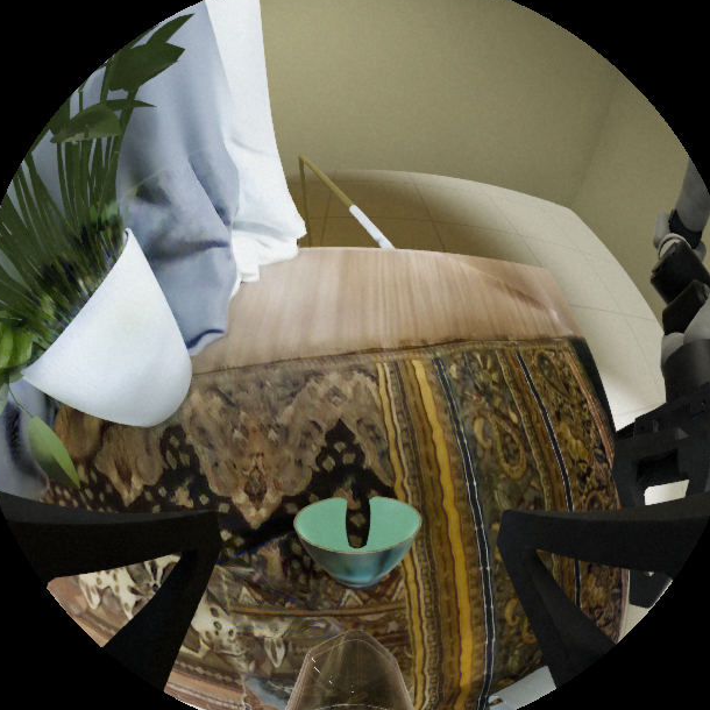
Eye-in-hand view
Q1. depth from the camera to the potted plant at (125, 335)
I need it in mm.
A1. It's roughly 132 mm from the lens.

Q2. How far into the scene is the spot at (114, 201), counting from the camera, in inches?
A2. 4.3 in from the camera.

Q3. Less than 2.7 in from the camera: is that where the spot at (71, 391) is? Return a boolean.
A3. False

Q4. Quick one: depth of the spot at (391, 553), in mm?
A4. 116 mm from the camera.

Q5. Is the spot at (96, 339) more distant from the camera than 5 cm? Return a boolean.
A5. True

